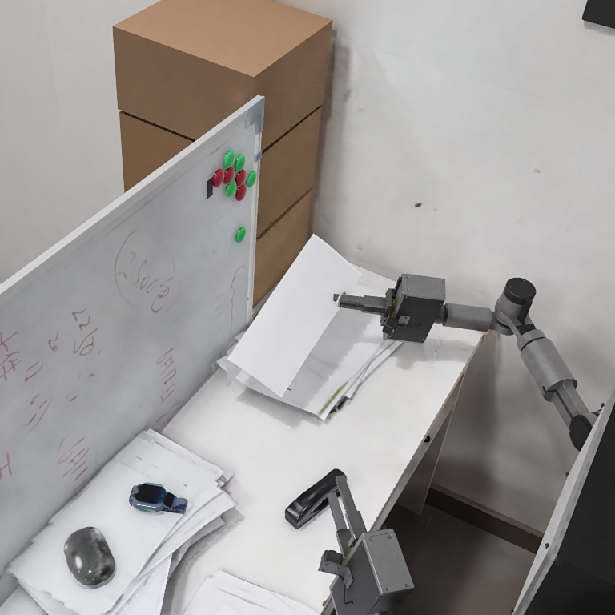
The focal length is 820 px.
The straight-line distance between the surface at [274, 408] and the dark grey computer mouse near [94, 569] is 0.45 metres.
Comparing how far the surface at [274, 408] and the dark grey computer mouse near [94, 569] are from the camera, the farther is the surface at [274, 408].
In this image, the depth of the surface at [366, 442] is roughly 1.44 metres.
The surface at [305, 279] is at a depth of 1.46 metres.
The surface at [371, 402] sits 1.51 metres from the camera.
